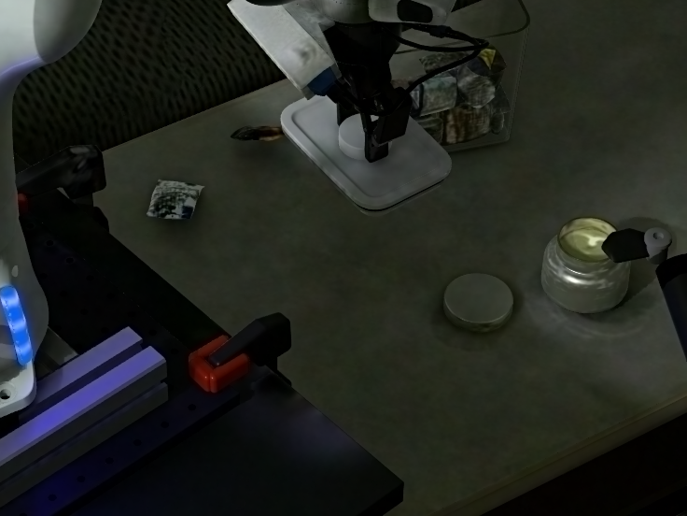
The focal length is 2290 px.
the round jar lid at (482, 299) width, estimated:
0.2 feet
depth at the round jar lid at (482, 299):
7.0 feet
